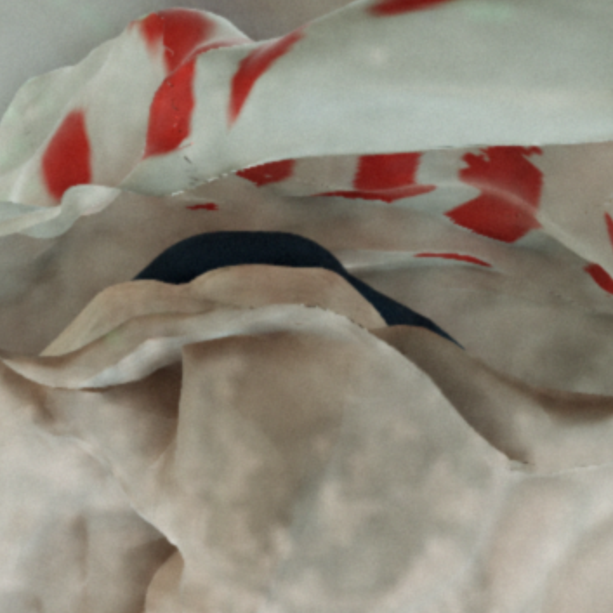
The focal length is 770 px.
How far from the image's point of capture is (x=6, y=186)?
0.632 feet

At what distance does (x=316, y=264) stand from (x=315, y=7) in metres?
0.113

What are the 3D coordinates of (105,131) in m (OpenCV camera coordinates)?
(-0.044, -0.038, 0.166)

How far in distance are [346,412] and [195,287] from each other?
0.337ft

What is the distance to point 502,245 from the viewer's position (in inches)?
10.80

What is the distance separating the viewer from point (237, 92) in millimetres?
113

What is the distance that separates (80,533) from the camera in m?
0.142

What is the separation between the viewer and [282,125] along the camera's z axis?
11.0 cm

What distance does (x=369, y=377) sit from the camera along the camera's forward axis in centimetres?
8.9

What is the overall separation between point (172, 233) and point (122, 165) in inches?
4.14

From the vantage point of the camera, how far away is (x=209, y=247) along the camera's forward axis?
0.687ft

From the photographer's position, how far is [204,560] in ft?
0.331

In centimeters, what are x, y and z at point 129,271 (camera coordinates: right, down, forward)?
(-6.2, -1.2, 26.4)

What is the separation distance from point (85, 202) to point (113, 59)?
0.178 ft

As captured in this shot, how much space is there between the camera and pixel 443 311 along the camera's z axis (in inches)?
10.74

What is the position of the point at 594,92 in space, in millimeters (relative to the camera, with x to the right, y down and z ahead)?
(36, -27, 102)
